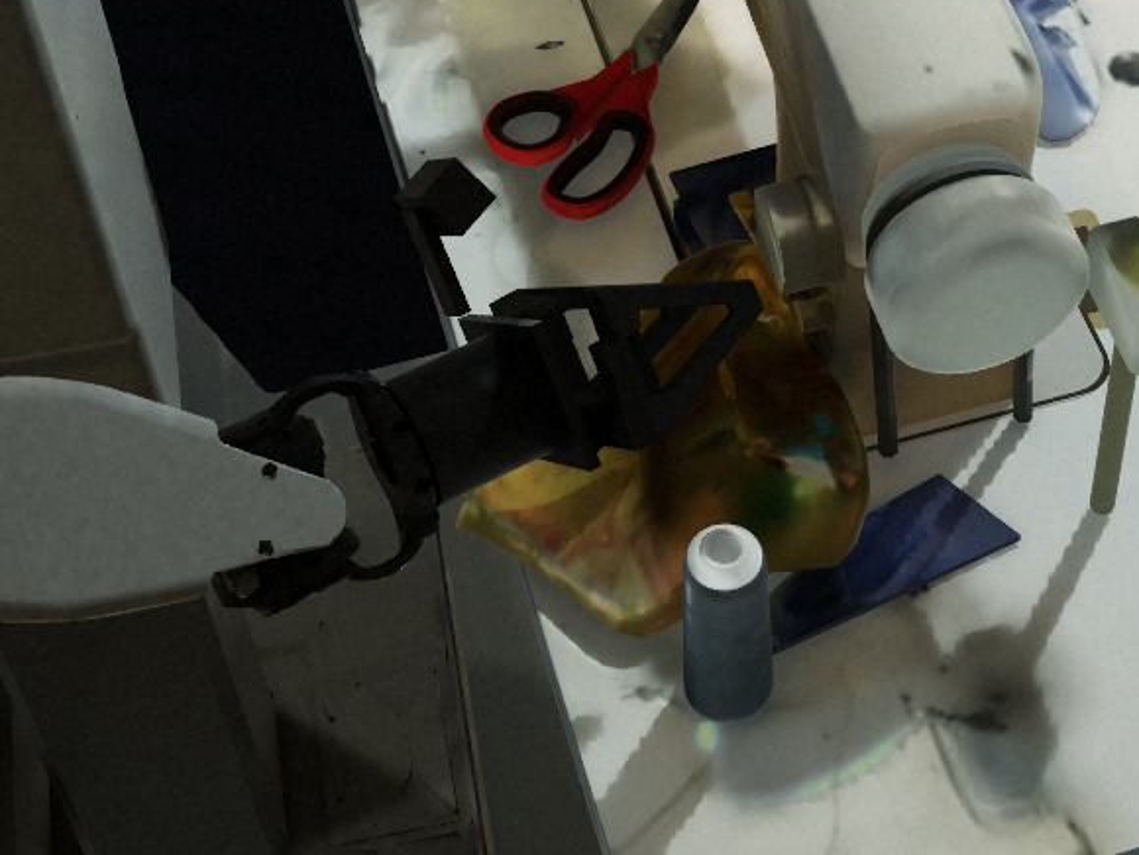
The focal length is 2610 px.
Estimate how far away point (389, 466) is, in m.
1.099
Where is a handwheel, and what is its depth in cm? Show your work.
Pixel: (996, 270)
Opposite edges: (877, 322), (1071, 225)
Size in the image = √((1071 - 877)² + (322 - 225)²) = 217 px
Physical size ≈ 9.0 cm
Distance from the camera = focal length · physical size / size in the image = 2610 · 9.0 / 217 = 108.2 cm
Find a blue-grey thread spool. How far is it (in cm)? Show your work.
Pixel: (715, 686)
Opposite edges: (683, 624), (769, 624)
Size in the image = 769 - 683 = 86 px
Physical size ≈ 3.7 cm
Distance from the camera = focal length · physical size / size in the image = 2610 · 3.7 / 86 = 112.3 cm
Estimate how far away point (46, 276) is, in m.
1.162
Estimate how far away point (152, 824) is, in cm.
161.1
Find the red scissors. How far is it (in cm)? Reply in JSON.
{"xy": [631, 95], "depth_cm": 138.2}
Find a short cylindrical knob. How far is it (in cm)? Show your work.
Pixel: (798, 228)
Opposite edges: (786, 180), (812, 286)
Size in the image = √((812 - 786)² + (286 - 180)²) = 109 px
Physical size ≈ 4.8 cm
Distance from the camera = focal length · physical size / size in the image = 2610 · 4.8 / 109 = 114.9 cm
